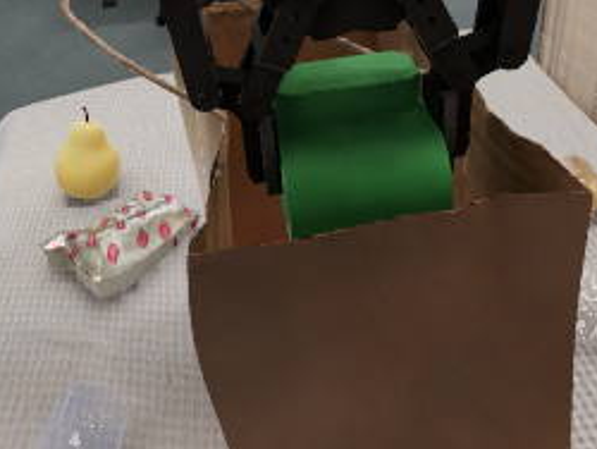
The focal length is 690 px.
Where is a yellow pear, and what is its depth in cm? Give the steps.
Pixel: (91, 165)
Opposite edges: (70, 195), (105, 133)
Size in pixels = sqrt((105 - 70)^2 + (195 - 133)^2) = 71 px
True size ≈ 7.9 cm
Distance from the camera = focal length * true size / size in pixels = 690 * 7.9 / 71 = 76.8 cm
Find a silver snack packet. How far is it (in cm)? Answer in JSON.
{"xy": [149, 230], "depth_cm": 67.9}
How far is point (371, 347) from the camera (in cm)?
27.6
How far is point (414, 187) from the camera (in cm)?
26.3
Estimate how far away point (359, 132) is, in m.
0.28
